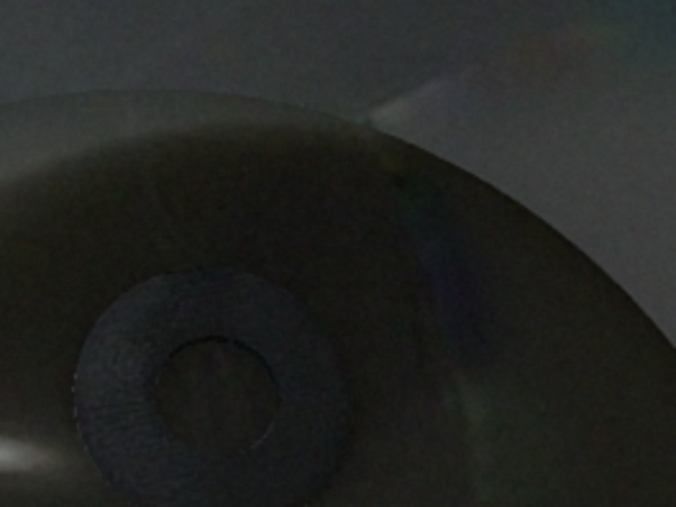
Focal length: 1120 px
What's the z-distance of the surface at column 487, row 42 from the camera? -> 0.233 m
Quick one: depth of the surface at column 638, row 359? -> 0.244 m
What's the camera depth reading for the surface at column 129, row 262? -> 0.219 m
Tell me if the surface at column 661, row 472 is beyond 0.55 m from the camera. Answer yes or no. -> No
Estimate how far the surface at column 638, row 359 lies from the surface at column 290, row 375 in the physical scene. -> 0.080 m
Camera distance of the surface at column 290, row 375? -> 0.217 m
